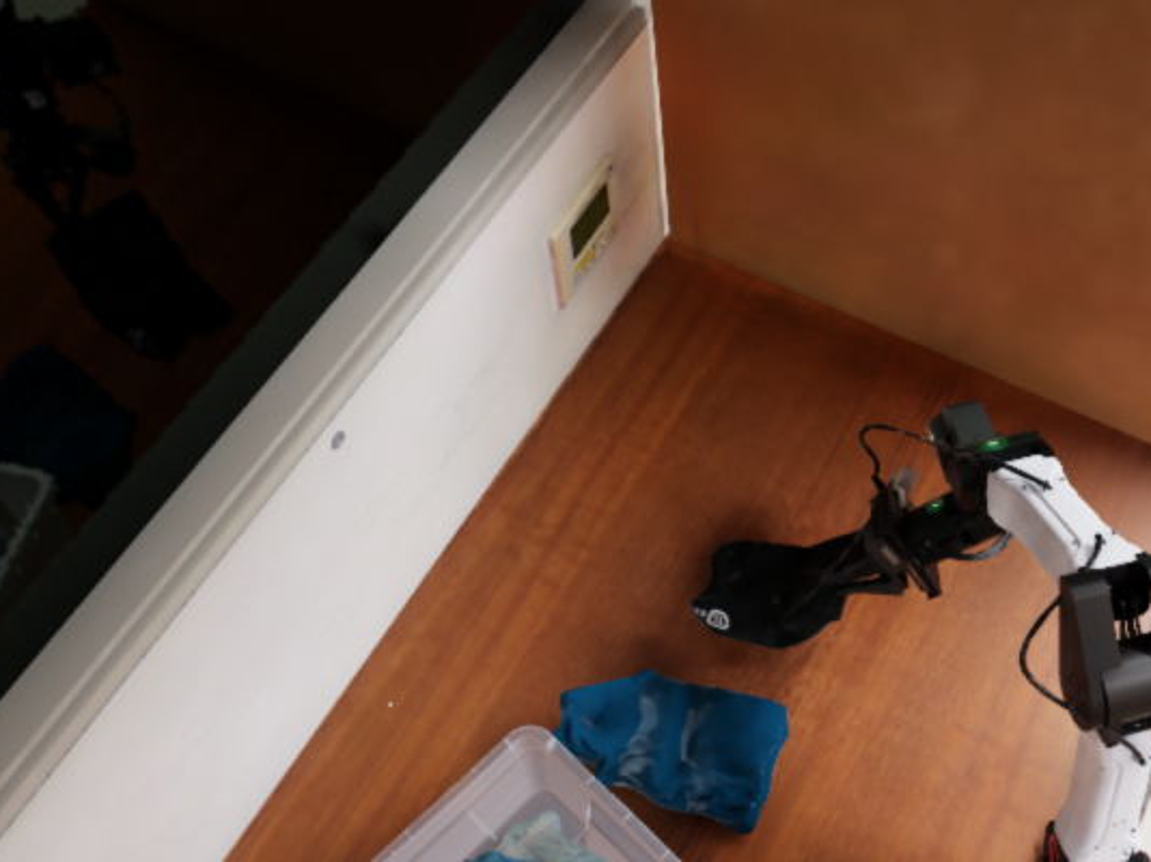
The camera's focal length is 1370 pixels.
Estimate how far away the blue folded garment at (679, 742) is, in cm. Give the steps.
Real size: about 22.5 cm
Edge pixels: (560, 704), (773, 772)
Size in the image = sqrt((773 - 560)^2 + (772 - 704)^2) = 224 px
Depth = focal length * real size / size in the image = 1370 * 22.5 / 224 = 137.6 cm
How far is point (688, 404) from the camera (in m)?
1.629
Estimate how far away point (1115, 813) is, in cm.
114.6
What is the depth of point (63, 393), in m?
0.940
